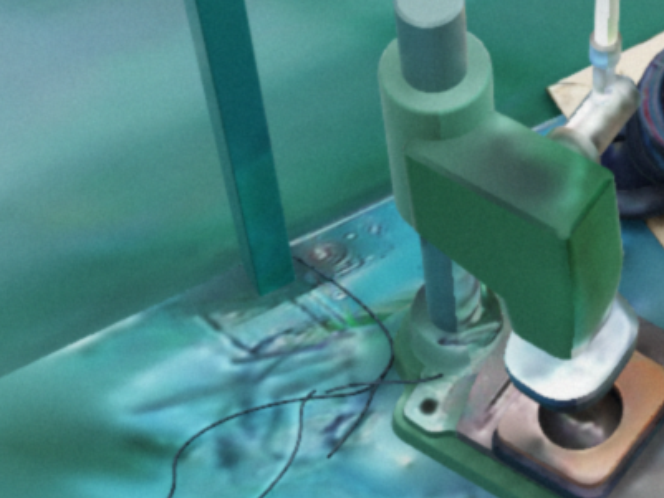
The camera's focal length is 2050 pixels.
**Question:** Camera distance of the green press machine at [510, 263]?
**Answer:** 1.17 m

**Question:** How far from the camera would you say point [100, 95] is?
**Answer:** 1.58 m

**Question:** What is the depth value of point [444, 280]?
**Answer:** 1.31 m

